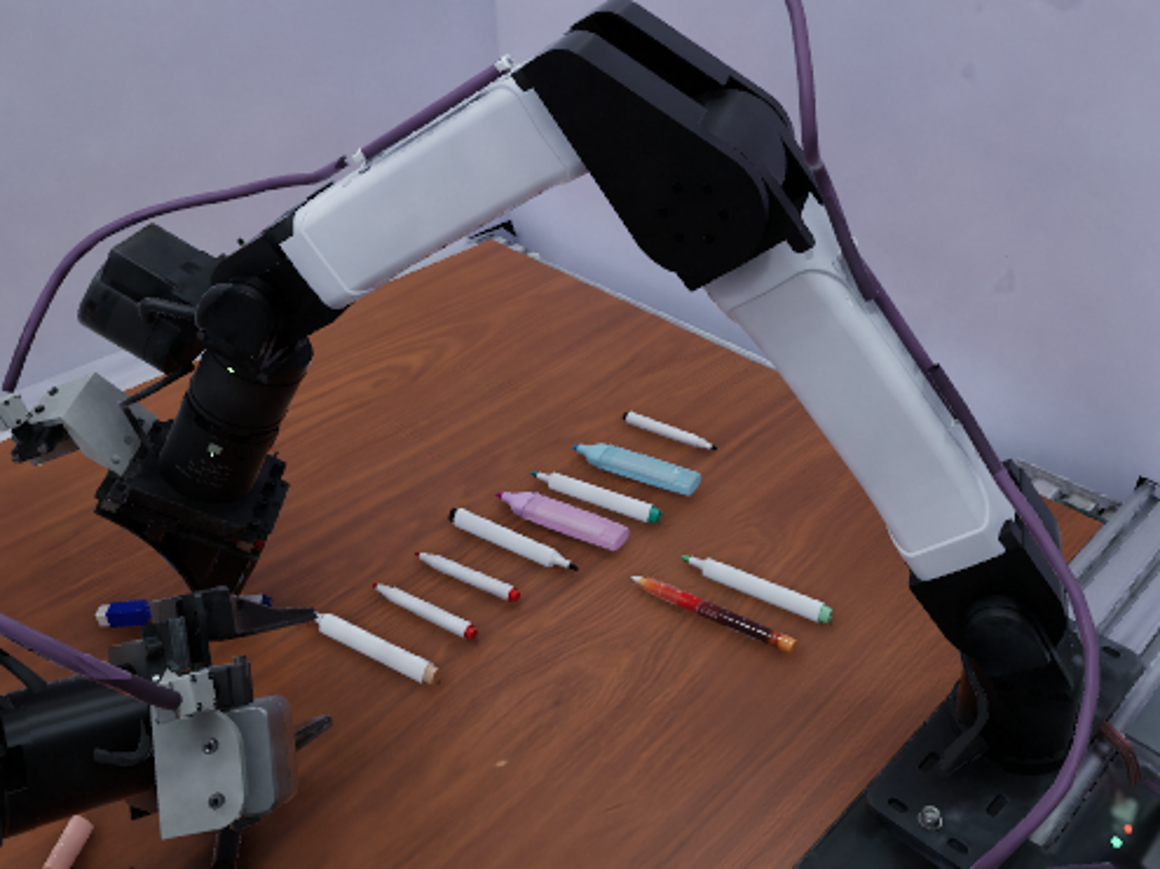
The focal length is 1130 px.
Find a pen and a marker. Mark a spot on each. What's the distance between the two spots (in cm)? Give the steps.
Pen: at (727, 621), depth ≈ 73.8 cm
Marker: at (748, 586), depth ≈ 76.6 cm
Gap in the image plane ≈ 2.3 cm
Depth gap = 76.6 - 73.8 = 2.8 cm
Distance = √(gap in the image plane² + depth gap²) = √(2.3² + 2.8²) = 3.6 cm
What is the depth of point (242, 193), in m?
0.65
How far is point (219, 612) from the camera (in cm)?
49.6
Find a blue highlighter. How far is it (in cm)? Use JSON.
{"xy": [622, 462], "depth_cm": 87.7}
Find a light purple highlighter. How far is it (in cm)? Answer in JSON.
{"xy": [601, 530], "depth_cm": 80.7}
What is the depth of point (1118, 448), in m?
0.88
